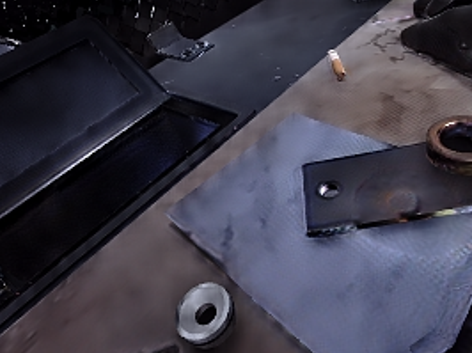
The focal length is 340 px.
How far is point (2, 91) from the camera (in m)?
0.33
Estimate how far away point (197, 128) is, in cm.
36.8
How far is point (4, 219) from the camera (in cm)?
30.4
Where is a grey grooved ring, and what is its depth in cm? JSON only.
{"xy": [219, 297], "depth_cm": 15.0}
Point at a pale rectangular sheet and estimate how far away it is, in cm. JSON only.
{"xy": [361, 275], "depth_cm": 15.3}
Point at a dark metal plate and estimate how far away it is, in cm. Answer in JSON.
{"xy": [373, 183], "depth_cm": 18.6}
